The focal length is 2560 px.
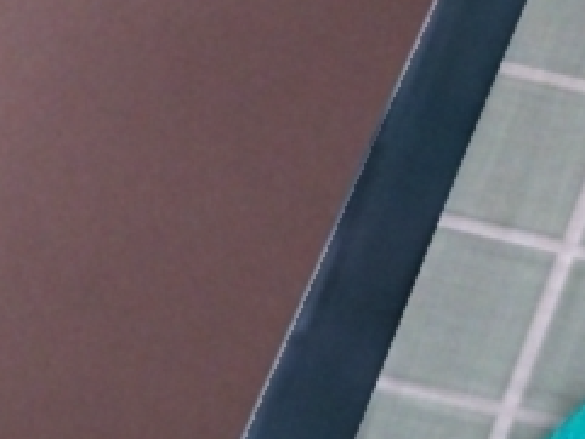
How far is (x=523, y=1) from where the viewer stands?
0.57 m

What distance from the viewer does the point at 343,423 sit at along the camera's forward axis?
1.740ft

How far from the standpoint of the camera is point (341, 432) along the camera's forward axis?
52.9 cm

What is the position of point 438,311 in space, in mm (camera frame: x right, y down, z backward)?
(31, 19, -536)

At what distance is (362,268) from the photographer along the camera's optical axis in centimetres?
54.5

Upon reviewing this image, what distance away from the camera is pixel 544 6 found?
0.56 m

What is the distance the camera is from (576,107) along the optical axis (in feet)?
1.81

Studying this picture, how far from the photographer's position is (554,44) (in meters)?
0.56

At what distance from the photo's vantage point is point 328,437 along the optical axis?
20.84 inches

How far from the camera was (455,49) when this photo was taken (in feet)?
1.86

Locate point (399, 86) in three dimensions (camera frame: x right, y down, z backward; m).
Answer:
(0.024, -0.029, -0.566)
